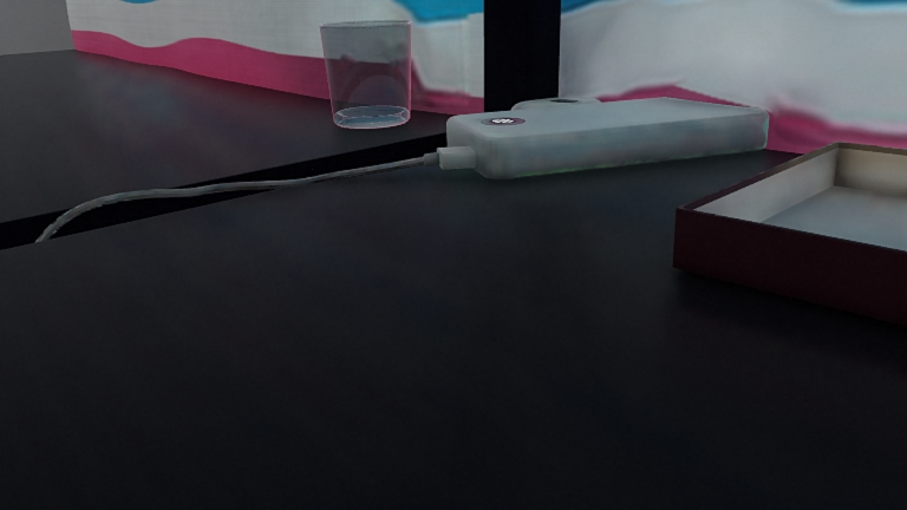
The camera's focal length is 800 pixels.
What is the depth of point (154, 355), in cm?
20.4
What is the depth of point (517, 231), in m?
0.290
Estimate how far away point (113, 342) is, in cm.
21.2
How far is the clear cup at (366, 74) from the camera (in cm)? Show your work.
Actual size ≈ 5.5 cm
Opposite edges: (327, 74), (410, 74)
Size in the image = 410 - 327 = 83 px
Depth = focal length · actual size / size in the image = 800 · 5.5 / 83 = 53.0 cm
